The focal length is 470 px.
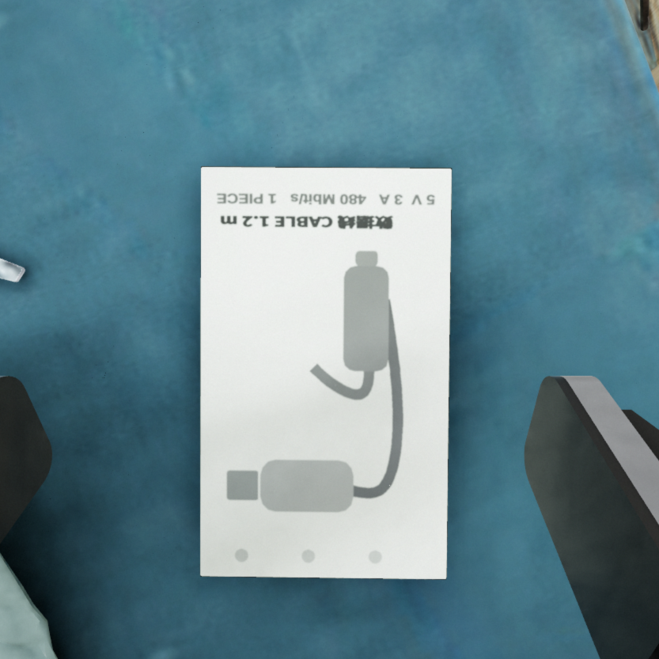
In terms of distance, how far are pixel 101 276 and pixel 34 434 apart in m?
0.086

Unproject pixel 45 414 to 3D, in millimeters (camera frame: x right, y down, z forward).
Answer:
(-93, 28, 160)

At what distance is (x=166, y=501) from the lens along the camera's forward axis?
15.8 cm

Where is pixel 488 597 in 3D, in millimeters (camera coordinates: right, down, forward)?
(53, 88, 152)

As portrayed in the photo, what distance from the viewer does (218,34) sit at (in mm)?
154

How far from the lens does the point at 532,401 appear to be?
0.150 metres

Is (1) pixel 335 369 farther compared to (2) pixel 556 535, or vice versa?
(1) pixel 335 369

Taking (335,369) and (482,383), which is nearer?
(335,369)

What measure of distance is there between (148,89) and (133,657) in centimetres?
18.7

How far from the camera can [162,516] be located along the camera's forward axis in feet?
0.517

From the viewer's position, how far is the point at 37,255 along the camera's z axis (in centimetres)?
15.9

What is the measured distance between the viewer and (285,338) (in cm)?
12.6

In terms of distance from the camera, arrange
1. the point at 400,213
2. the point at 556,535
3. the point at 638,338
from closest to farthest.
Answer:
1. the point at 556,535
2. the point at 400,213
3. the point at 638,338

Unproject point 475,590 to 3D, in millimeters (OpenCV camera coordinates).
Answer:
(48, 86, 152)

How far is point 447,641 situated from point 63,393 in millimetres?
151

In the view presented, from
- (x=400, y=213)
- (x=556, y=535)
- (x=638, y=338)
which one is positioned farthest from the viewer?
(x=638, y=338)

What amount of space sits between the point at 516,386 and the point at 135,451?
12.7 cm

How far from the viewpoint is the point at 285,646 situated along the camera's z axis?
6.13 inches

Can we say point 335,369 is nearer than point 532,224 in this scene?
Yes

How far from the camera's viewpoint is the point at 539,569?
0.150 m

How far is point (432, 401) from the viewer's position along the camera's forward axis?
12.4cm

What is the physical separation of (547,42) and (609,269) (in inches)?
2.98

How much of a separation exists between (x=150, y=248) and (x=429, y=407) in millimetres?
102
